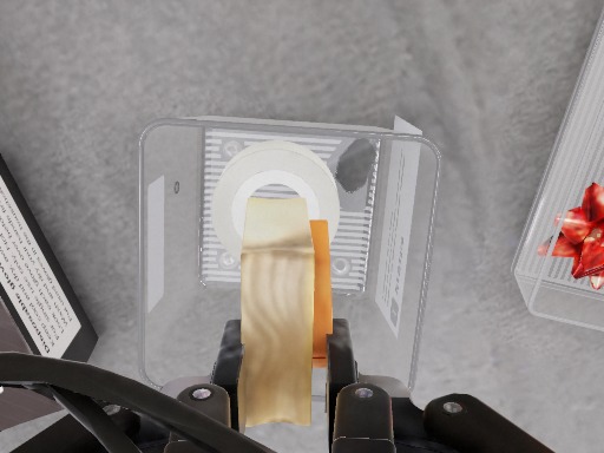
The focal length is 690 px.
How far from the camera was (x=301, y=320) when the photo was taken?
180mm

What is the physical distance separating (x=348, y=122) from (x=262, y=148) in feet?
0.137

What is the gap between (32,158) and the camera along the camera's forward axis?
304 millimetres

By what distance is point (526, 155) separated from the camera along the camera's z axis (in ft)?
1.004

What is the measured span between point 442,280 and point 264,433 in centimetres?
11.8

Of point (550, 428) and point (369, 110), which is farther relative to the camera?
point (550, 428)

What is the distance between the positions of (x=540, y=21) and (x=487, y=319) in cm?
13.6

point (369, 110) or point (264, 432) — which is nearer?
point (369, 110)

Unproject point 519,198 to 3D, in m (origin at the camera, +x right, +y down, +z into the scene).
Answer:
(0.097, -0.012, 0.311)

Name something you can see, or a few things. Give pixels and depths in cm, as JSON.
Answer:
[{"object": "cream strip", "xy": [283, 257], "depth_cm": 17.6}]

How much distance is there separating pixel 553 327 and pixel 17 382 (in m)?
0.289

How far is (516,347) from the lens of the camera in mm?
334

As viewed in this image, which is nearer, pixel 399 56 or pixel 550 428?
pixel 399 56

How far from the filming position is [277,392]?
0.615 ft

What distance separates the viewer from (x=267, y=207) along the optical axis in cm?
21.1

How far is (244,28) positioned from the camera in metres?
0.287

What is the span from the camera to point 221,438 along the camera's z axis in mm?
88

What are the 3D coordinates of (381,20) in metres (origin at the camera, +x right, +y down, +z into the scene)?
(0.033, -0.085, 0.287)
